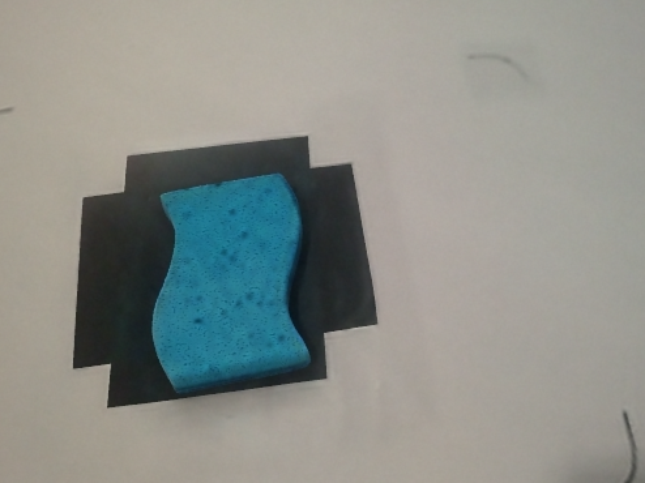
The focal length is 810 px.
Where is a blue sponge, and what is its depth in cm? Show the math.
Location: (216, 247)
Edges: (162, 287), (293, 279)
Apparent size = √((293 - 162)² + (287 - 279)²) = 131 px
Actual size ≈ 6.4 cm
Distance from the camera = focal length × actual size / apparent size = 810 × 6.4 / 131 = 39.6 cm
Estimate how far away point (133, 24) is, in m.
0.532
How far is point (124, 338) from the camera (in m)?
0.403
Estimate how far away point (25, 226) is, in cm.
44.0
